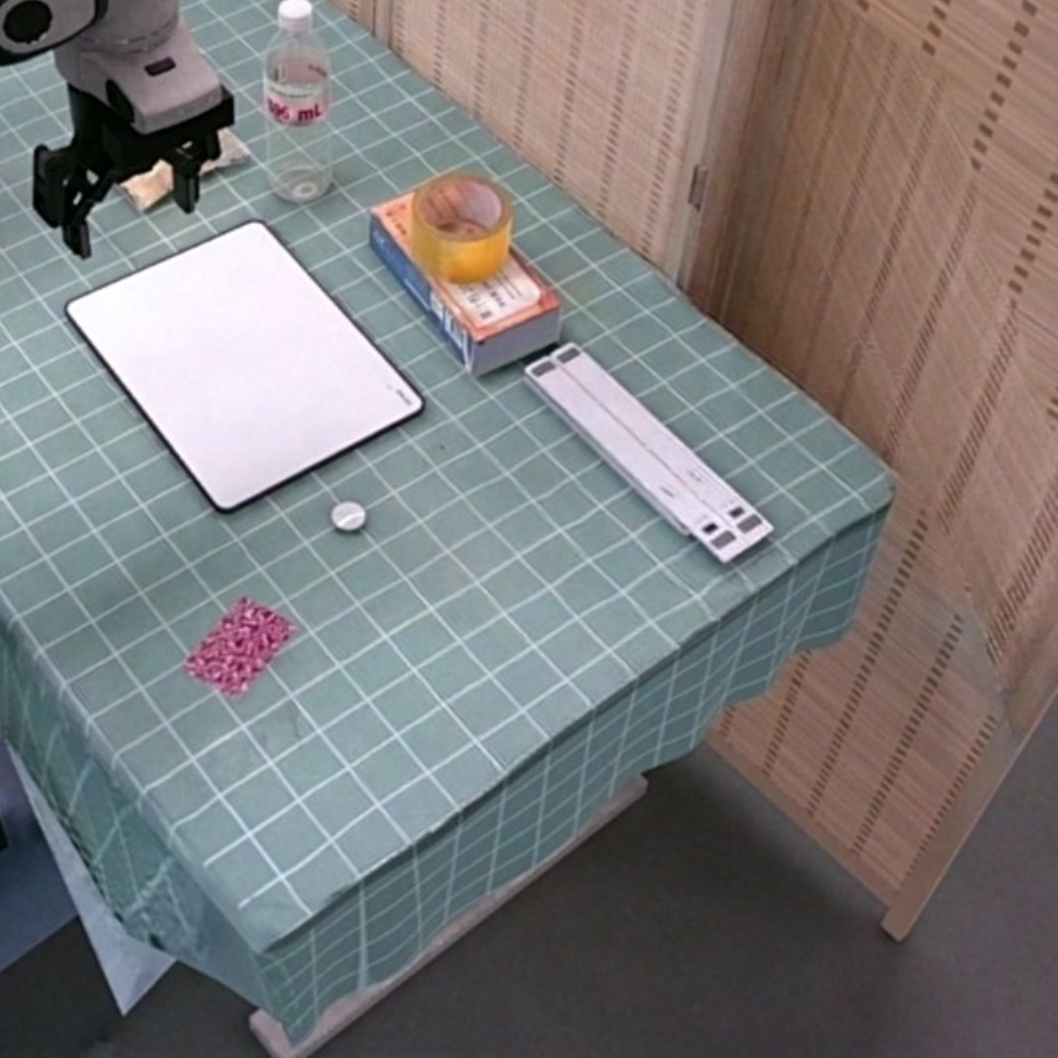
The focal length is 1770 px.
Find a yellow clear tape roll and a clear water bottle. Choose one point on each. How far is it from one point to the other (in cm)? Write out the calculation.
Yellow clear tape roll: pixel (462, 256), depth ~ 164.0 cm
Clear water bottle: pixel (296, 127), depth ~ 171.5 cm
Offset across the image ~ 20.9 cm
Depth offset = 171.5 - 164.0 = 7.5 cm
Straight-line distance = sqrt(offset across the image**2 + depth offset**2) = sqrt(20.9**2 + 7.5**2) = 22.2 cm
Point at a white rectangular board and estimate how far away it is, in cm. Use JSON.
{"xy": [171, 333], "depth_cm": 167.1}
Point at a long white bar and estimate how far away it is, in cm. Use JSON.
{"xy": [606, 429], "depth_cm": 160.4}
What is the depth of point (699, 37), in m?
1.573
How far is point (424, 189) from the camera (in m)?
1.669
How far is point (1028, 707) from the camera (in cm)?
167.1
